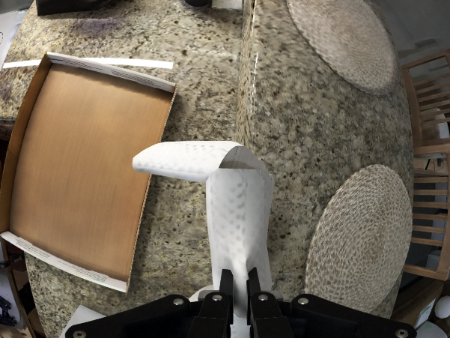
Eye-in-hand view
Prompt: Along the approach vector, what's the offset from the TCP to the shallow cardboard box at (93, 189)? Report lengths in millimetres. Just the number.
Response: 213

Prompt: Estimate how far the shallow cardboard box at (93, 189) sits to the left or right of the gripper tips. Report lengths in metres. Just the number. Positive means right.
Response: -0.278

